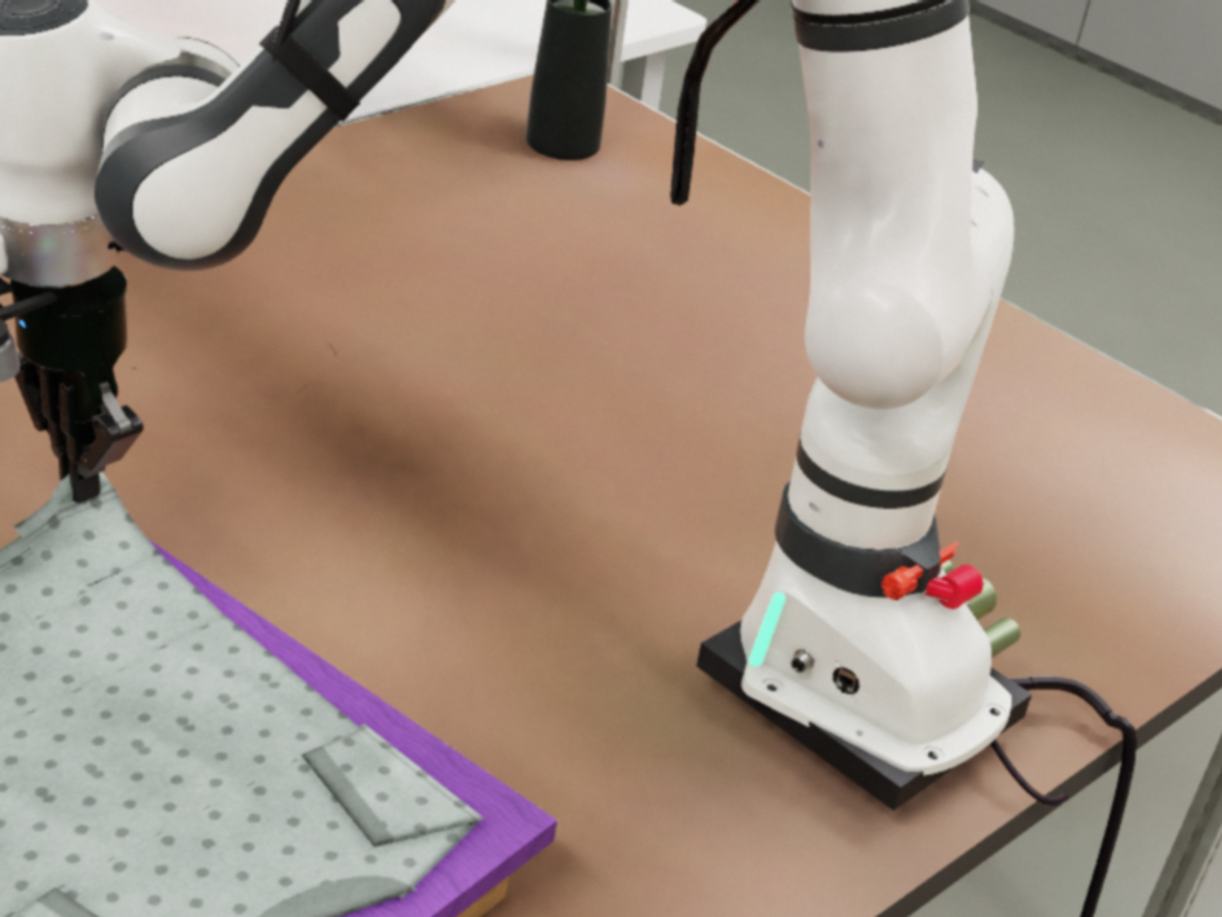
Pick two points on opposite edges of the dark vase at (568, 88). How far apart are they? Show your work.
True size ~ 17.2 cm
Edge pixels: (561, 158), (577, 12)
Apparent size = sqrt((577 - 561)**2 + (158 - 12)**2) = 147 px
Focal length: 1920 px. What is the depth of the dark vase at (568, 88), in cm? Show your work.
Distance = focal length * true size / apparent size = 1920 * 17.2 / 147 = 224.7 cm
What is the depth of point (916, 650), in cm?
141.6
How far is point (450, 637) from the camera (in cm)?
154.3
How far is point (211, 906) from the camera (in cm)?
118.7
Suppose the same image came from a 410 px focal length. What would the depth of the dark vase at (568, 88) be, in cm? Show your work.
Distance = focal length * true size / apparent size = 410 * 17.2 / 147 = 48.0 cm
